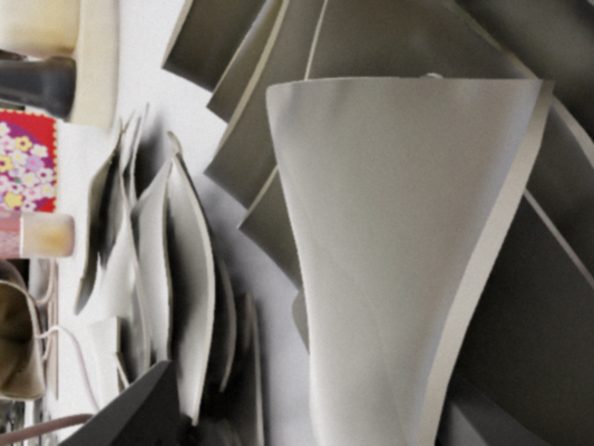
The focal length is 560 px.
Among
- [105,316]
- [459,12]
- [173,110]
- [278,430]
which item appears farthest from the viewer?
[173,110]

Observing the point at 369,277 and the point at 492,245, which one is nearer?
the point at 492,245

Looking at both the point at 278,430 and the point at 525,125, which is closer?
the point at 525,125

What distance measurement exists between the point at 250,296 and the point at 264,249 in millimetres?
51

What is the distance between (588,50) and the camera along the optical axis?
0.128 m

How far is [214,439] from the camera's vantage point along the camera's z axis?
12.14 inches

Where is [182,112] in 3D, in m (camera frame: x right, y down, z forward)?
(-0.083, -0.080, 0.404)

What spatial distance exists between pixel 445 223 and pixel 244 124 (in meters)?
0.148

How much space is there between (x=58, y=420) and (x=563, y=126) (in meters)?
0.341

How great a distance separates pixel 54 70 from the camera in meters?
0.557

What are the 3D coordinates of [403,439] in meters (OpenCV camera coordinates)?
(0.018, 0.036, 0.094)

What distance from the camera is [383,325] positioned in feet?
0.356

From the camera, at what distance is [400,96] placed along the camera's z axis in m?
0.110

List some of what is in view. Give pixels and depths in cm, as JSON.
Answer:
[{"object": "dark grey tapered cylinder", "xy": [58, 81], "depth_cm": 55.9}]

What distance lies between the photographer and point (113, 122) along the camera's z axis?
1.911ft

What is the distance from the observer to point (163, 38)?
0.445 m

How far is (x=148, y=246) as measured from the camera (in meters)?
0.319

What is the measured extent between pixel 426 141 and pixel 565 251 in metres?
0.042
